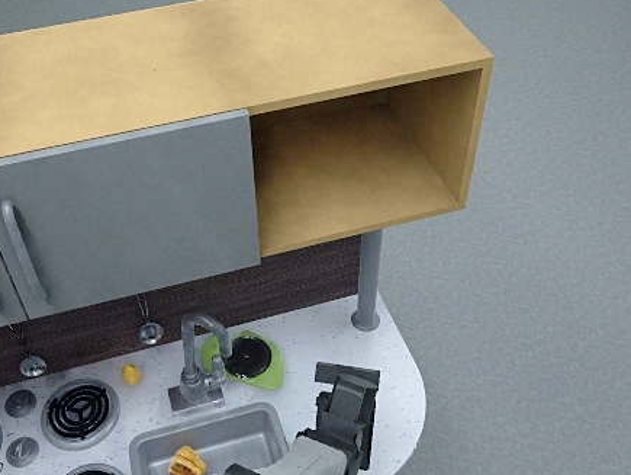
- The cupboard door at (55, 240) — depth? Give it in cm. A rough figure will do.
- 77 cm
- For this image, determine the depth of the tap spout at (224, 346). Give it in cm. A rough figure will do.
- 112 cm
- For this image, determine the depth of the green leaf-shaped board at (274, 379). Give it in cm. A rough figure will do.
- 129 cm
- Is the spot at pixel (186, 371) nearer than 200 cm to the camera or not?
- yep
